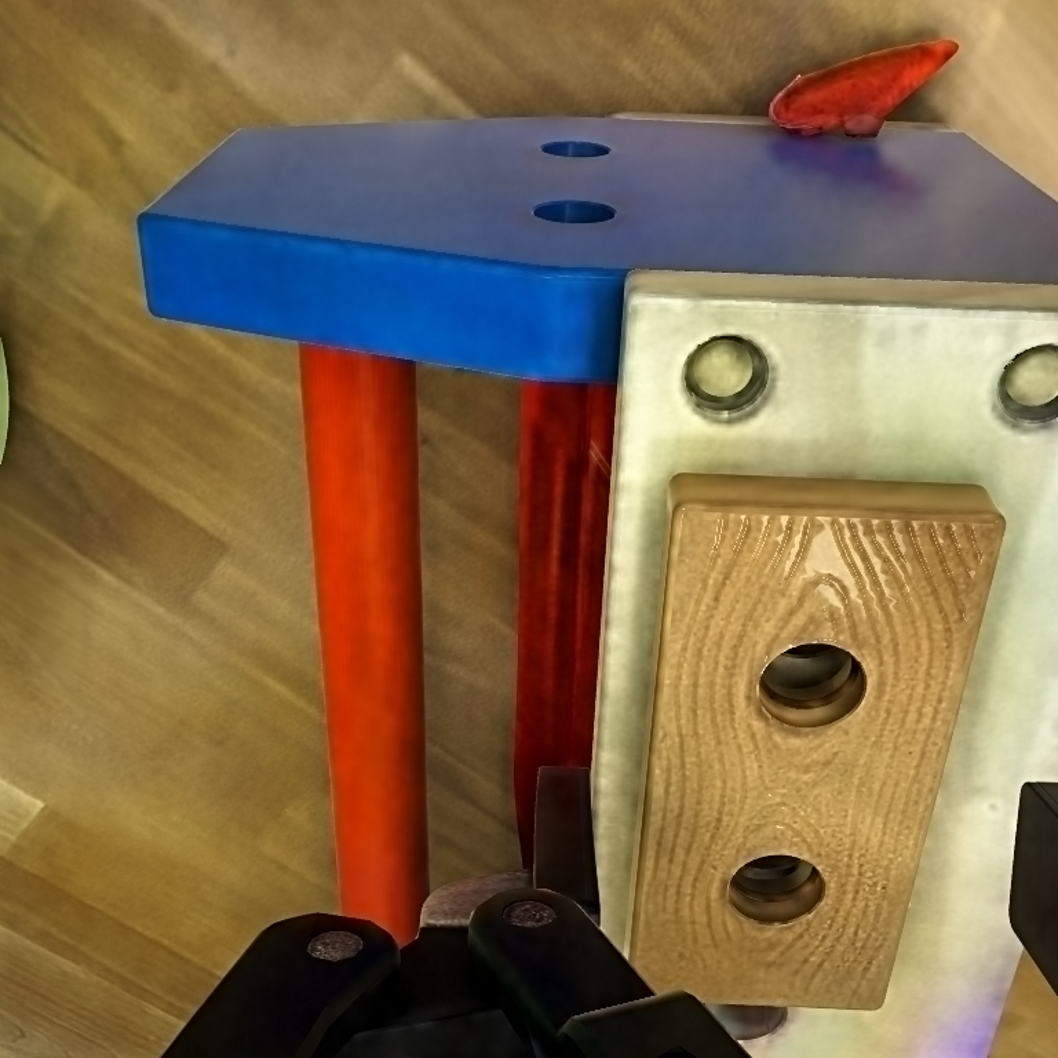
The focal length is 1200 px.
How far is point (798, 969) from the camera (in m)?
0.182
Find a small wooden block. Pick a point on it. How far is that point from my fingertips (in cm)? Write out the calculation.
Where the fingertips would meet: at (795, 828), depth ≈ 16.8 cm
Small wooden block: at (794, 543), depth ≈ 14.5 cm
Ahead = object depth − fingertip depth = 14.5 − 16.8 = -2.3 cm
Right of the fingertips ≈ -0.5 cm
Down from the fingertips ≈ -4.0 cm
Total distance = √(ahead² + right² + down²) = √((-2.3)² + (-0.5)² + (-4.0)²) = 4.6 cm
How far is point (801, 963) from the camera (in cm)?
18.1
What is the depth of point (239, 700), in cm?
32.5
